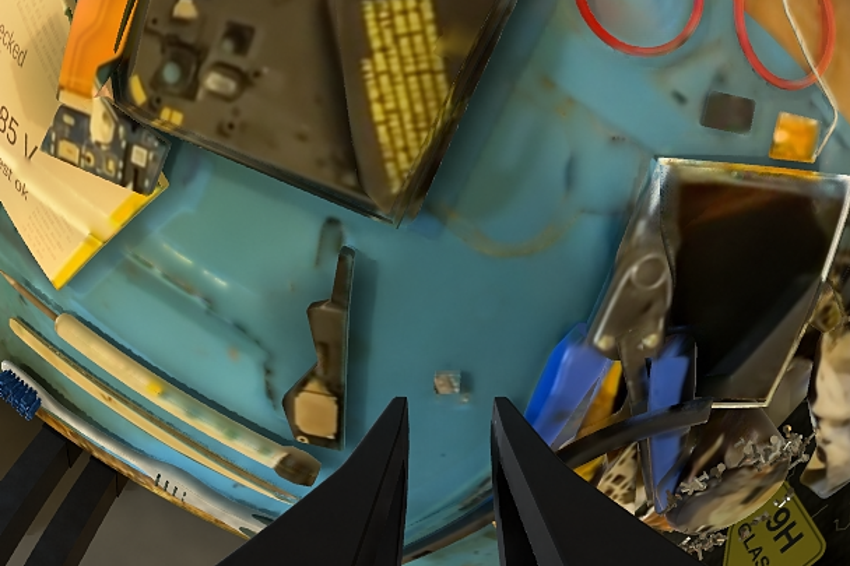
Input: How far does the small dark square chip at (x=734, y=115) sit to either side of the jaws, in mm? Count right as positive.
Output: 68
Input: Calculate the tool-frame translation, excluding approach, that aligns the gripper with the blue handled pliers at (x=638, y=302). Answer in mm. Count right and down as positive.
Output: 44, -25
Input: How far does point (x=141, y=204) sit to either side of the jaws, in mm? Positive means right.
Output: -77
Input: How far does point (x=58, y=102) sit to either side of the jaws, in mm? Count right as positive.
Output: -102
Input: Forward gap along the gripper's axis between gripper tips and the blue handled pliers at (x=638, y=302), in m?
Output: 0.009
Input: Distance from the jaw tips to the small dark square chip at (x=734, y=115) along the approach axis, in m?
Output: 0.018
